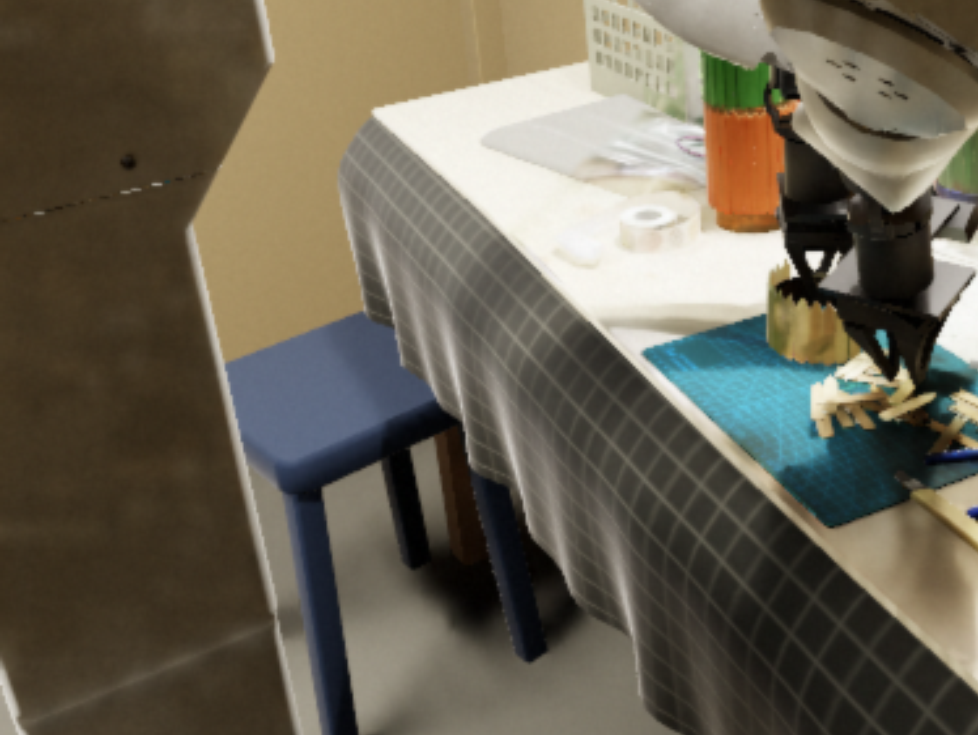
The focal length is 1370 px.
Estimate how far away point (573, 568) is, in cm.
130.5
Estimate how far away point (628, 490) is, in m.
1.133
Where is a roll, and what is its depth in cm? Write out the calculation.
Position in the image: (636, 234)
Edges: (562, 230), (700, 219)
Span in the image = √((700 − 562)² + (230 − 219)²) = 138 px
Real span ≈ 14.7 cm
Distance = focal length × real span ÷ span in the image = 1370 × 14.7 ÷ 138 = 145.9 cm
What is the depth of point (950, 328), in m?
1.222
